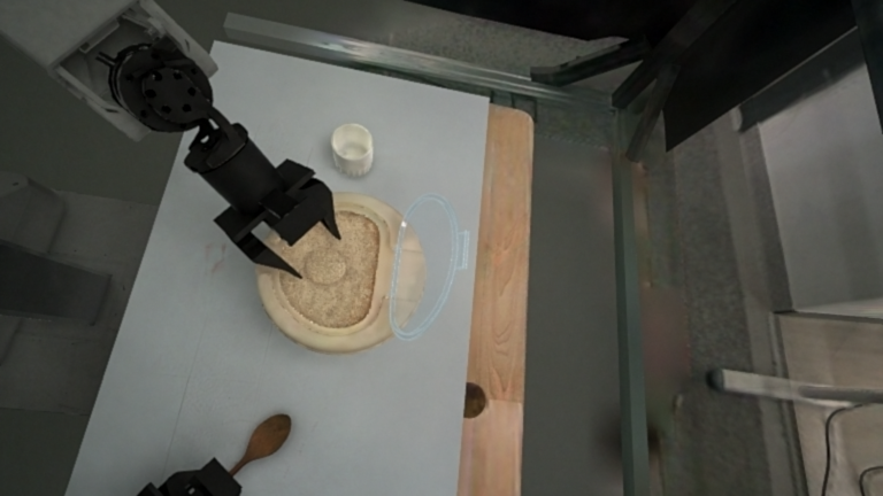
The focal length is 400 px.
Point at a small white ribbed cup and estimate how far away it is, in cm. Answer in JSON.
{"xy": [345, 150], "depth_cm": 67.8}
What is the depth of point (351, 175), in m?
0.665
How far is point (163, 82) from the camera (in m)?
0.296
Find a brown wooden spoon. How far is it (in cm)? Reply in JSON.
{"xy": [265, 436], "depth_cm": 54.6}
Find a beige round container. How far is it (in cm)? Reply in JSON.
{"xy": [420, 248], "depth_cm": 44.9}
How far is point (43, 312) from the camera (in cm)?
76.9
